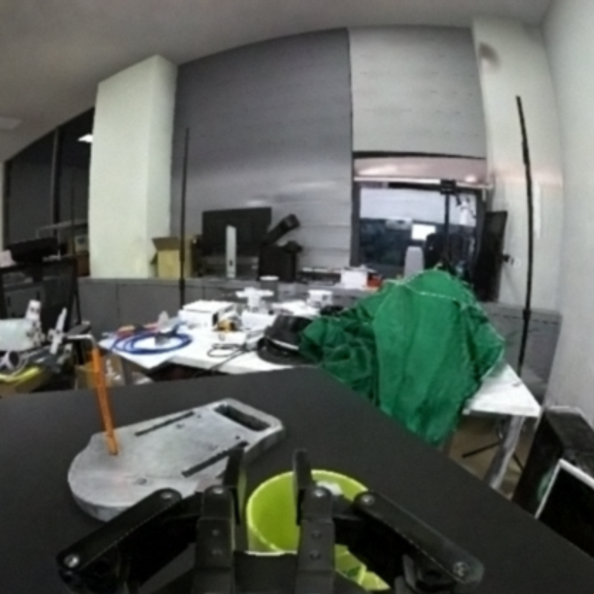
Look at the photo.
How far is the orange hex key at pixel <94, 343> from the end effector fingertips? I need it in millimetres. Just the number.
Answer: 252
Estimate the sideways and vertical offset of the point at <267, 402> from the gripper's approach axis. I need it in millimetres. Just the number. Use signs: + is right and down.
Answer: -12, 107
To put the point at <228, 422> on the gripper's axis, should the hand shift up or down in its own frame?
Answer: down
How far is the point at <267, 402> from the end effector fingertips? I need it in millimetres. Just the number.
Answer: 391
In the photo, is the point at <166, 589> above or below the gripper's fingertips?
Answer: below
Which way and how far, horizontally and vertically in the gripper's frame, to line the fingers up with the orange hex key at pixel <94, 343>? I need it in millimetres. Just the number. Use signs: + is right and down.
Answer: -189, -35
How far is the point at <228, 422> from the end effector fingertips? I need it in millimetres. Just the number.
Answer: 292
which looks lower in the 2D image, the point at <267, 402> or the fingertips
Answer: the fingertips
